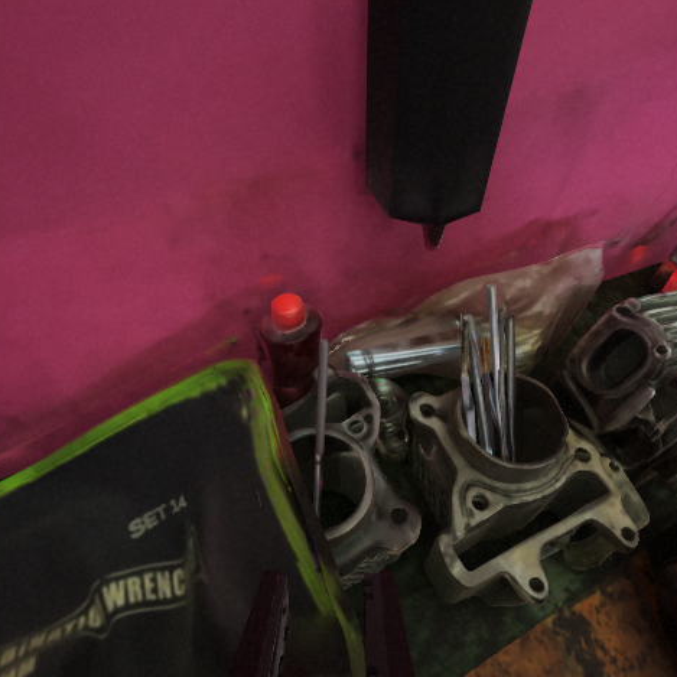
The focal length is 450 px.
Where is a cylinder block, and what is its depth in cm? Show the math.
Pixel: (472, 478)
Edges: (427, 503), (624, 474)
Size in the image = √((624 - 427)² + (503 - 474)²) = 199 px
Physical size ≈ 12.6 cm
Distance from the camera = focal length · physical size / size in the image = 450 · 12.6 / 199 = 28.5 cm
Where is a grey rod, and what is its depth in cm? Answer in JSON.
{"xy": [324, 383], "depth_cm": 23.0}
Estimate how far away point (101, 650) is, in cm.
24.3
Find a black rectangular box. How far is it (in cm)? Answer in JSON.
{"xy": [443, 98], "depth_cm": 18.2}
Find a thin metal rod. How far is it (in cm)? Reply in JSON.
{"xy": [511, 378], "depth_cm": 27.5}
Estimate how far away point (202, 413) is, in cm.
27.9
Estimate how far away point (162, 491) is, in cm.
28.7
